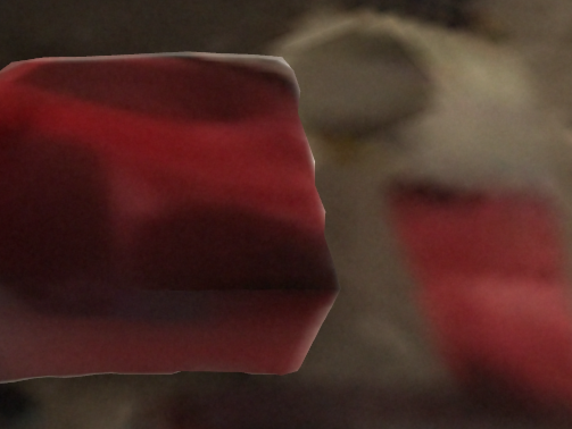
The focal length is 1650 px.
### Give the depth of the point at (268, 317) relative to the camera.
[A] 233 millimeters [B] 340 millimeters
B

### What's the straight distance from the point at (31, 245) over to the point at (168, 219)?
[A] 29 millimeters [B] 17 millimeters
A

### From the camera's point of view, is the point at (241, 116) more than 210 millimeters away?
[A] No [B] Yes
B

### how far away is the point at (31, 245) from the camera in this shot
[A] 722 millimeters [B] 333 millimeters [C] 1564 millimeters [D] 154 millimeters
B

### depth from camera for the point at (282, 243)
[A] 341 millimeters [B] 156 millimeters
A

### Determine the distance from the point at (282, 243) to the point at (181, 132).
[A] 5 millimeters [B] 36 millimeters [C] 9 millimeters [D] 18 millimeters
B

